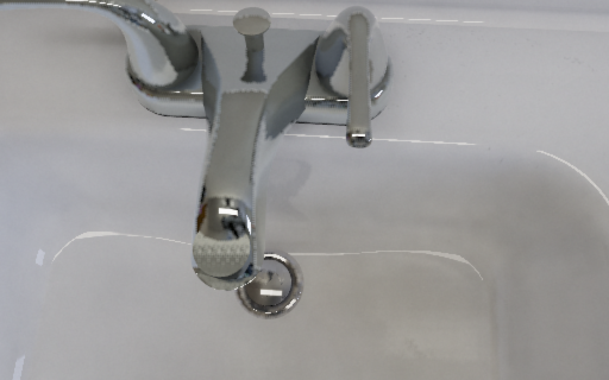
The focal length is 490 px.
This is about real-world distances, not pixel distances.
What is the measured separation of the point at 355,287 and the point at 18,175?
255 mm

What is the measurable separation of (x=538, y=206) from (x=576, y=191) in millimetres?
32

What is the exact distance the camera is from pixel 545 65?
0.934ft

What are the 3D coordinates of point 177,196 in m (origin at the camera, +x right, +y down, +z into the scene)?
(-0.094, 0.005, 0.362)

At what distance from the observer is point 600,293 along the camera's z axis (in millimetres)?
272

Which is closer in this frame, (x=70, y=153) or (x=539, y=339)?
(x=70, y=153)

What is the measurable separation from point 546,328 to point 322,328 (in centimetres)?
15.7

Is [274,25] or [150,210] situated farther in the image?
[150,210]

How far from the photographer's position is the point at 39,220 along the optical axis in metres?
0.372

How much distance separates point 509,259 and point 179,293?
25.4 centimetres

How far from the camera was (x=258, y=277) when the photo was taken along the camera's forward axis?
15.15 inches

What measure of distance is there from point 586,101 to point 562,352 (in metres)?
0.153

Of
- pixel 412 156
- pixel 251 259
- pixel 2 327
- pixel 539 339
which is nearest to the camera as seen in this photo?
pixel 251 259

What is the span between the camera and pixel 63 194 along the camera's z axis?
0.364m

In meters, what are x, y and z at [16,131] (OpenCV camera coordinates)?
(-0.169, -0.034, 0.285)

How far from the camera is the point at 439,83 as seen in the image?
11.14 inches

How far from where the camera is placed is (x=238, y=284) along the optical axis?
0.206m

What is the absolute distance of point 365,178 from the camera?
0.311 m

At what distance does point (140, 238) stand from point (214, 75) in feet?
0.659

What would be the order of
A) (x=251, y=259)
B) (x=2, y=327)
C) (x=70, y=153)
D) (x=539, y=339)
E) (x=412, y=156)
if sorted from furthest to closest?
(x=2, y=327) → (x=539, y=339) → (x=70, y=153) → (x=412, y=156) → (x=251, y=259)

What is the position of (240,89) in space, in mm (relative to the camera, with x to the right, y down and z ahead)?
(-30, -47, 227)

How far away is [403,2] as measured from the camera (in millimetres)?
286

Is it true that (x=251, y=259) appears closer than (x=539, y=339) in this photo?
Yes
